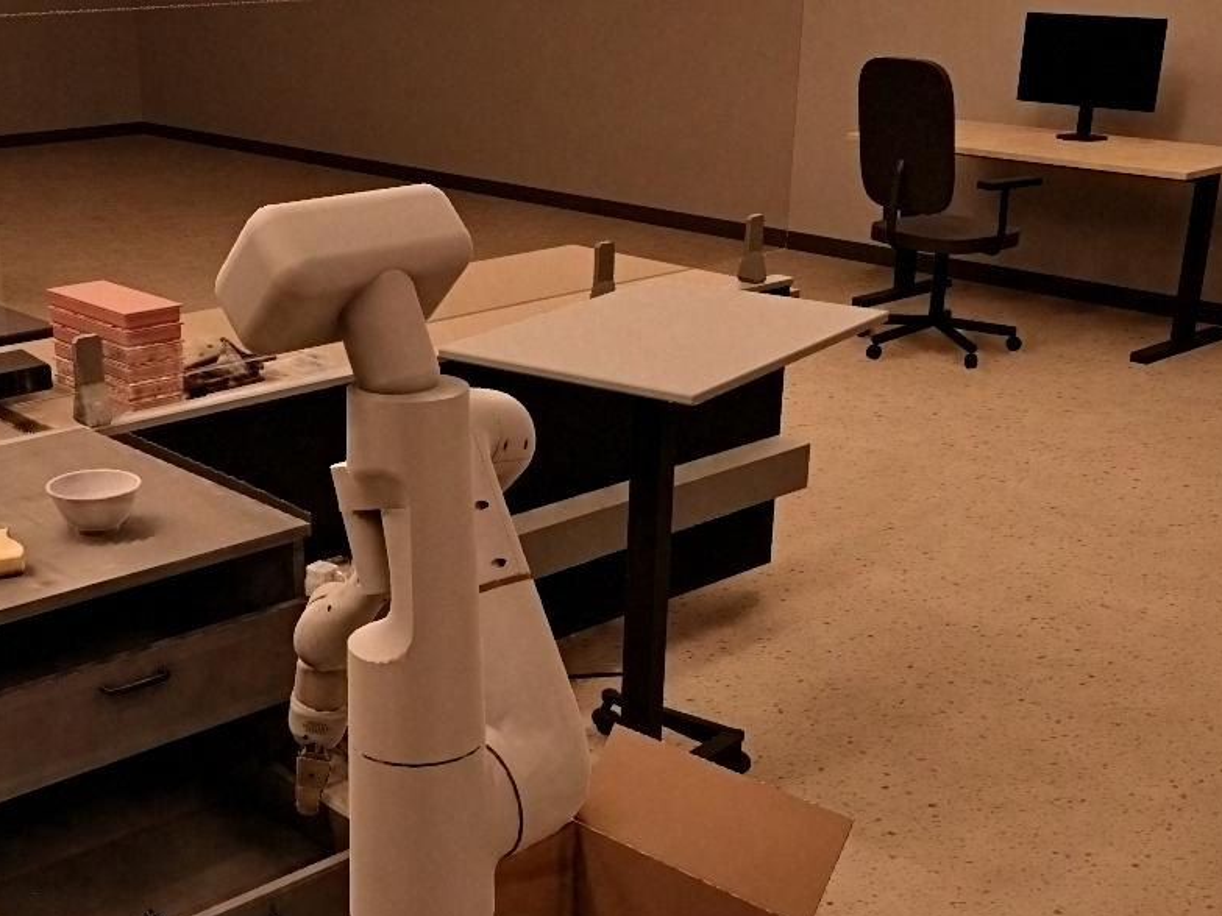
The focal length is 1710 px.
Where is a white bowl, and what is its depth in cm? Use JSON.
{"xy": [100, 515], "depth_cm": 231.8}
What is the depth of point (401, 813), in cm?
169.5
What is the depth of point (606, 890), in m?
2.778
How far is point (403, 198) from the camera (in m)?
1.614
